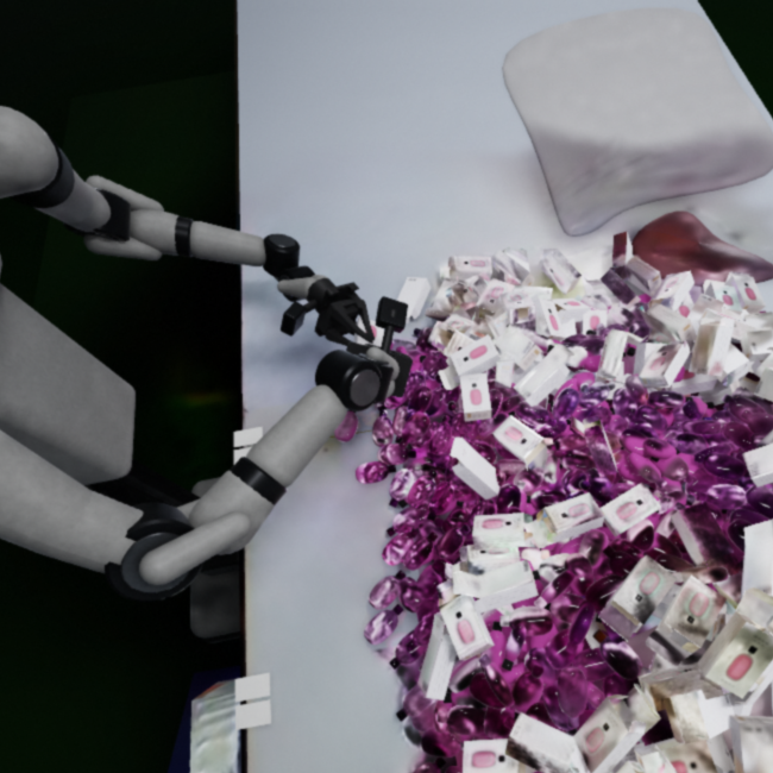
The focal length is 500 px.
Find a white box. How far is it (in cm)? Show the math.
Pixel: (481, 561)
Opposite edges: (446, 567), (518, 547)
Size in the image = √((518 - 446)² + (567 - 547)²) = 75 px
Real size ≈ 11.9 cm
Depth = focal length · real size / size in the image = 500 · 11.9 / 75 = 79.3 cm
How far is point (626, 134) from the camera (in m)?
1.21
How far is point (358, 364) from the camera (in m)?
0.59
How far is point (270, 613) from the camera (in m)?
0.85
